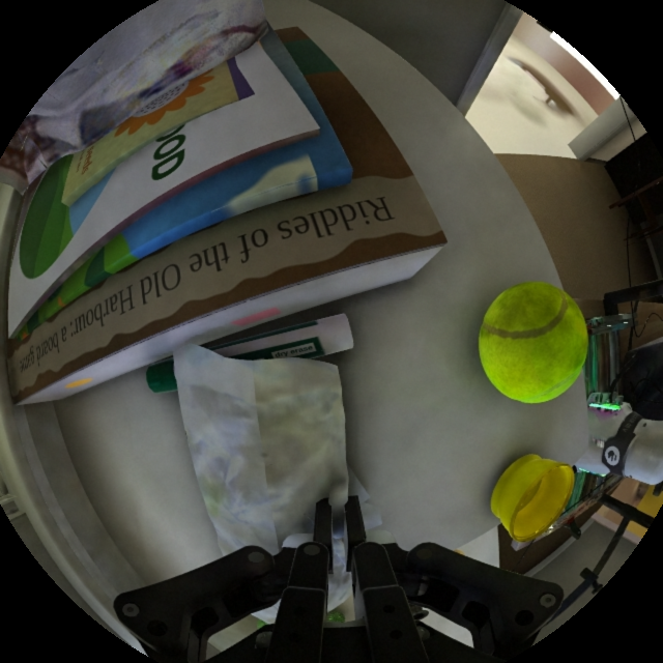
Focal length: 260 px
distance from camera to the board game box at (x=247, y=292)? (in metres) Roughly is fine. Somewhere near 0.09 m.
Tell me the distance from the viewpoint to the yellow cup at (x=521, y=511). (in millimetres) Roughly 120 mm.
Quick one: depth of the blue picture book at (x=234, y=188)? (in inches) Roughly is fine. Looks like 3 in.
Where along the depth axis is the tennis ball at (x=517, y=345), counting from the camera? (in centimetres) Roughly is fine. Around 9 cm.
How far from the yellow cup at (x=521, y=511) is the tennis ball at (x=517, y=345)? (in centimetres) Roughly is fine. Somewhere around 14 cm.
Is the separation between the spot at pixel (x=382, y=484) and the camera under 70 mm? no
